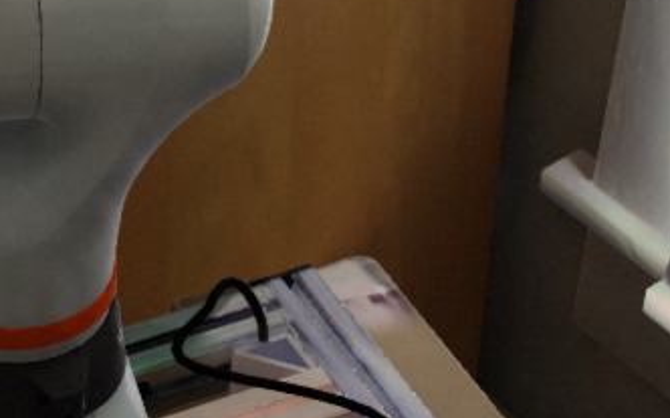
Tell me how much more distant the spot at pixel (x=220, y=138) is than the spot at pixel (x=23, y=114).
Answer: About 0.71 m.
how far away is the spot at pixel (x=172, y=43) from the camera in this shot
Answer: Maybe 1.90 m.
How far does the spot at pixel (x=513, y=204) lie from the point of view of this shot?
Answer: That's 2.94 m.
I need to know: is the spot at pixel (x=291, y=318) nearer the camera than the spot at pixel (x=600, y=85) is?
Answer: Yes.
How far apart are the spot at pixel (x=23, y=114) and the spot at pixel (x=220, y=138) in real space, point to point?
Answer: I get 0.72 m.
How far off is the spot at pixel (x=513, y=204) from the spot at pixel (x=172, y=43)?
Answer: I get 1.07 m.
